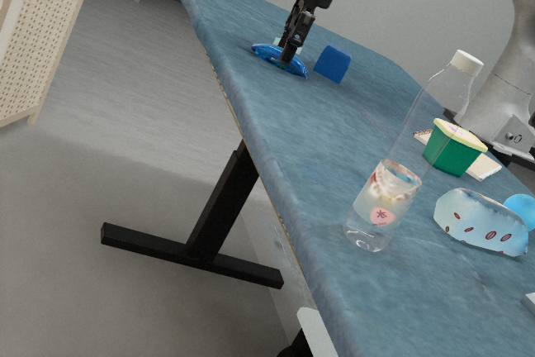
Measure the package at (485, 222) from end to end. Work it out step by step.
Physical size ~ 14.6 cm
Endpoints: (435, 203), (528, 240)
Size in the image = sqrt((528 - 435)**2 + (240 - 203)**2) = 100 px
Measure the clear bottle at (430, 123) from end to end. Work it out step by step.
Physical size ~ 23.1 cm
Endpoints: (358, 246), (471, 55)
Size in the image = sqrt((471 - 358)**2 + (246 - 55)**2) = 222 px
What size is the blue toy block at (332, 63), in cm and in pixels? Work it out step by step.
Physical size ~ 7.2 cm
Endpoints: (325, 76), (341, 47)
Size in the image = sqrt((341 - 325)**2 + (76 - 47)**2) = 33 px
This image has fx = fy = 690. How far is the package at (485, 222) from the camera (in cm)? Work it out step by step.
Distance from the camera = focal length * physical size / size in the image = 690 * 14.6 / 100 = 100.7 cm
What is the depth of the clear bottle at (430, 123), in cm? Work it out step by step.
Distance from the camera = focal length * physical size / size in the image = 690 * 23.1 / 222 = 71.8 cm
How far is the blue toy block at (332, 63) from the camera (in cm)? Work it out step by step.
Distance from the camera = focal length * physical size / size in the image = 690 * 7.2 / 33 = 150.5 cm
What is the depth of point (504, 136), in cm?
159.8
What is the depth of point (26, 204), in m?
1.839
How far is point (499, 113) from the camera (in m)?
1.572
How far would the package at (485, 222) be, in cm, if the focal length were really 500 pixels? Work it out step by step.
Distance from the camera = focal length * physical size / size in the image = 500 * 14.6 / 100 = 73.0 cm
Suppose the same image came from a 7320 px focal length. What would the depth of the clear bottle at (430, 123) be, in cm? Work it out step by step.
Distance from the camera = focal length * physical size / size in the image = 7320 * 23.1 / 222 = 761.7 cm
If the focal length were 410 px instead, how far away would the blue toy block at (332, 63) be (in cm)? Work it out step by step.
Distance from the camera = focal length * physical size / size in the image = 410 * 7.2 / 33 = 89.5 cm
